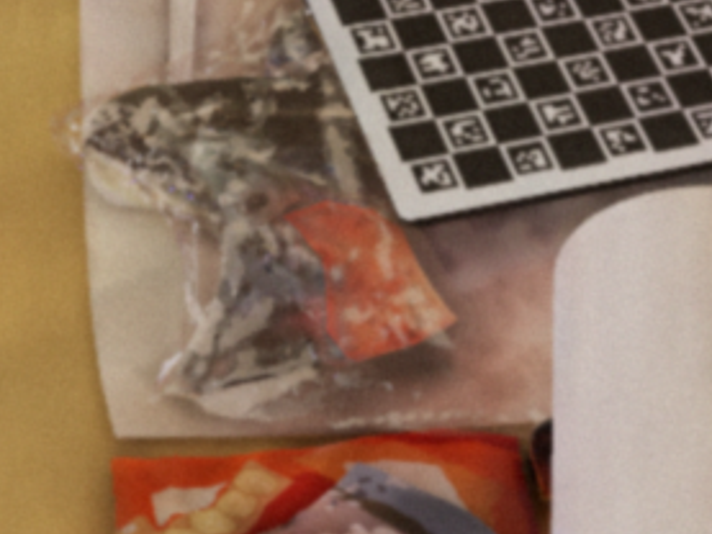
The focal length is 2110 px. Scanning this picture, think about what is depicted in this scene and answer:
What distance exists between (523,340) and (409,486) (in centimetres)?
10.7

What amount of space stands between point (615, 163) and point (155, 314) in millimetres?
193

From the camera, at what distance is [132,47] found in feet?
3.048

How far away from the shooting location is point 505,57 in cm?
88.0

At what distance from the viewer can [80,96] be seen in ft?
3.002

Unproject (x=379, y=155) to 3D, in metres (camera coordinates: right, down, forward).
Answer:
(0.009, -0.044, 0.840)

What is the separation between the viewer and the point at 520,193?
2.724 feet

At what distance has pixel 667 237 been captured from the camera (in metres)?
0.733

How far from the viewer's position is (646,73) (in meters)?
0.878

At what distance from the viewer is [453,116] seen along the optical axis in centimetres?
85.6

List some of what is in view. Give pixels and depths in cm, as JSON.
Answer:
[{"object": "clear plastic bag", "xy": [348, 281], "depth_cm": 80.3}]

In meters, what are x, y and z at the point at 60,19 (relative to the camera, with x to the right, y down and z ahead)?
(-0.131, -0.110, 0.942)

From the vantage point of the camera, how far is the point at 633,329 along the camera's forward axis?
0.718 m

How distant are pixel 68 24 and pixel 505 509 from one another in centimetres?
31.5
